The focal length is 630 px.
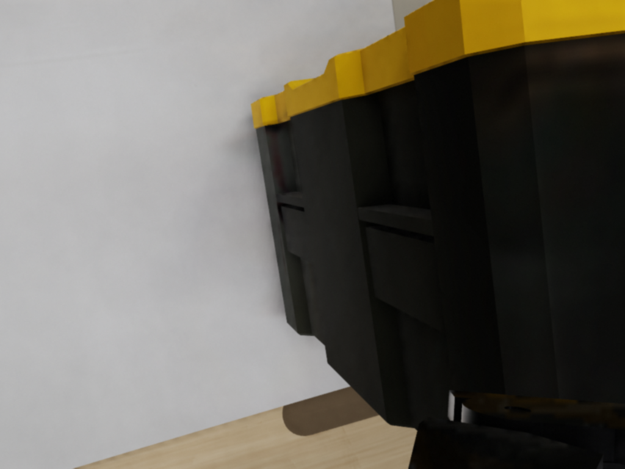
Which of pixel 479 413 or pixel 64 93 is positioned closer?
pixel 479 413

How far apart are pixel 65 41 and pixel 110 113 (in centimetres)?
5.2

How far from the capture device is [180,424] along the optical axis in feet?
1.49

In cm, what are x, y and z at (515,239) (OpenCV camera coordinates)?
(5.1, 0.1, 15.9)

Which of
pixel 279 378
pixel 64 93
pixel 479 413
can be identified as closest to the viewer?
pixel 479 413

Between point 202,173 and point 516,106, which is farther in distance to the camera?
point 202,173

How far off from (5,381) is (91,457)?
7.8 cm

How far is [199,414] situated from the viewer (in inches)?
17.94

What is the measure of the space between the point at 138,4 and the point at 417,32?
0.971 feet

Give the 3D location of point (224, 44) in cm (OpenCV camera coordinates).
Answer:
(-6.1, -13.1, 43.5)

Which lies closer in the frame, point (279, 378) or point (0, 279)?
point (0, 279)

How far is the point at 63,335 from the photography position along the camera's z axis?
0.42m

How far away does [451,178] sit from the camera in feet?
0.58

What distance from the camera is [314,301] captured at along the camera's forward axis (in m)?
0.39

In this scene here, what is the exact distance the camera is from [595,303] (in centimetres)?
16.2

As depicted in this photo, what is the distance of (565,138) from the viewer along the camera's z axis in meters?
0.15

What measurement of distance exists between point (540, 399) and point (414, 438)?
47.7cm

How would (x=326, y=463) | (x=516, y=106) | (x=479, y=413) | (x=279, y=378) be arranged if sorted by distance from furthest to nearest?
(x=326, y=463) → (x=279, y=378) → (x=516, y=106) → (x=479, y=413)

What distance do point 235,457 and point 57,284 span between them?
190 mm

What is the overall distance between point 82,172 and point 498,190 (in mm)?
328

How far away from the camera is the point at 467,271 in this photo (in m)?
0.18

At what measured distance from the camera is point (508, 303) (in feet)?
0.54

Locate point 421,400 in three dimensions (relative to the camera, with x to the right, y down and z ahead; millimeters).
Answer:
(43, 66, 249)
